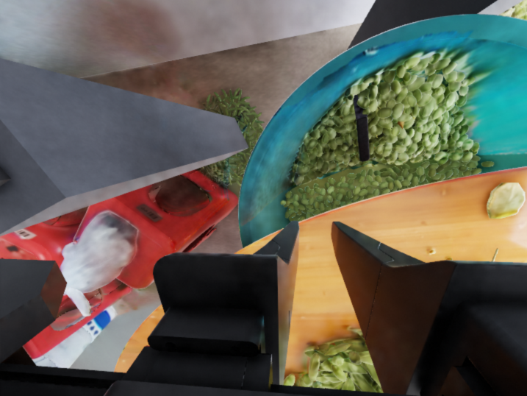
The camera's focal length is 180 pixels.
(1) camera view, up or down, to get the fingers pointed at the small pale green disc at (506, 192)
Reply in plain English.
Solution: To line up on the small pale green disc at (506, 192), the camera view shows the gripper should go up.
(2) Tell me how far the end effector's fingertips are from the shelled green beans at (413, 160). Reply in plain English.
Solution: Measured at the fingertips, my distance to the shelled green beans is 25.4 cm.
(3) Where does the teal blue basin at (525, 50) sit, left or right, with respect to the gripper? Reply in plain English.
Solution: In this image, the teal blue basin at (525, 50) sits on the gripper's right.
